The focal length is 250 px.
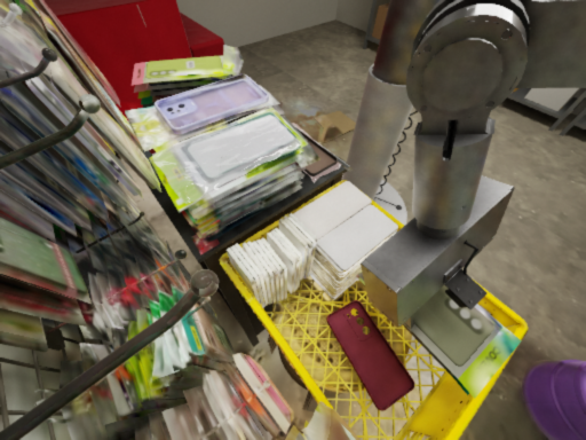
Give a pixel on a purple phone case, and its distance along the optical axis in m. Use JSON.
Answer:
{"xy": [215, 108], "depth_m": 0.421}

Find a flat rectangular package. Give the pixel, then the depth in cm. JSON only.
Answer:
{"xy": [269, 141], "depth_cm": 39.9}

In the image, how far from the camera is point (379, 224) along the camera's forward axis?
1.584 ft

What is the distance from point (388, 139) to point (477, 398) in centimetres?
70.4

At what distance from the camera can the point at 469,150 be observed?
16.2 centimetres

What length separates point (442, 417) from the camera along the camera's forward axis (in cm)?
34.7

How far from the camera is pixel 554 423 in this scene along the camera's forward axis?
2.929 feet

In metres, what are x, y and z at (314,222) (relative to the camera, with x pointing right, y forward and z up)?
(0.041, 0.485, -0.005)

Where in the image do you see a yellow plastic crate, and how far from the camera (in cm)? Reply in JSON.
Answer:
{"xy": [453, 416], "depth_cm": 32.9}

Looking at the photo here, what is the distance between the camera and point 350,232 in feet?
1.54

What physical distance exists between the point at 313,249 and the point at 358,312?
171 mm

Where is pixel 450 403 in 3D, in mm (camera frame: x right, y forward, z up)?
(223, 360, -261)

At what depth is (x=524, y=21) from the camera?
0.445 ft

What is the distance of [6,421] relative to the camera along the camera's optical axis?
21.8 cm

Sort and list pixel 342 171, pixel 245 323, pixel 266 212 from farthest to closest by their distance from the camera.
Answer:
1. pixel 245 323
2. pixel 342 171
3. pixel 266 212

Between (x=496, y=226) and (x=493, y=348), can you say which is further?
(x=493, y=348)

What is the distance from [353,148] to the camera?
3.036 ft

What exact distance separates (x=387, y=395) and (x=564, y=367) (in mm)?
1021

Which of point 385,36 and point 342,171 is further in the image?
point 385,36

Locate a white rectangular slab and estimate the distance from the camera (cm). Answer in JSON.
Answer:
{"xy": [346, 206], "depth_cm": 50.9}

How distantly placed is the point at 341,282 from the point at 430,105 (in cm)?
35.0
